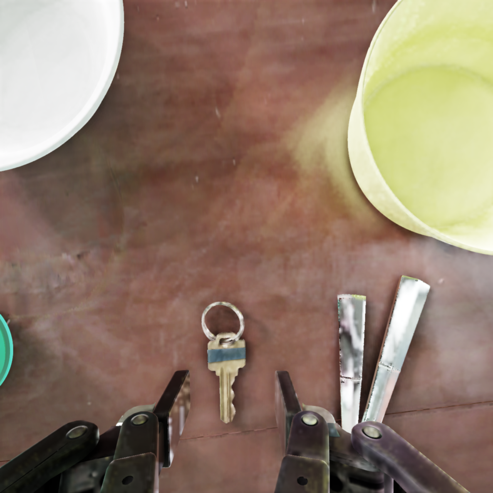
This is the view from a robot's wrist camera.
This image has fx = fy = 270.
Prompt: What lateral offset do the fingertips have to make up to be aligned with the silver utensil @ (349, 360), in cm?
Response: 6.4 right

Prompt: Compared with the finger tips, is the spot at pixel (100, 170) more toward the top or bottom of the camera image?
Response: top

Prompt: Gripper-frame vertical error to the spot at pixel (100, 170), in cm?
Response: 11.6 up

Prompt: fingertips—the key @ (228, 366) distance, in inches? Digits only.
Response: 0.5

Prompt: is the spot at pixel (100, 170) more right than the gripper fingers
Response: no

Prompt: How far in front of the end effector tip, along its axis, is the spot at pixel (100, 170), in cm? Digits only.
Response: 1.5

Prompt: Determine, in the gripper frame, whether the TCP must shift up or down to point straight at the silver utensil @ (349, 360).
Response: up

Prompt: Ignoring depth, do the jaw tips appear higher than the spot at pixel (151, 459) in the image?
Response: yes

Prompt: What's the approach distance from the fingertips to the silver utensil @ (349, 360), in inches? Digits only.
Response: 0.3

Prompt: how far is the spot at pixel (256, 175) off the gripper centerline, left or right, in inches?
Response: 0.5 right

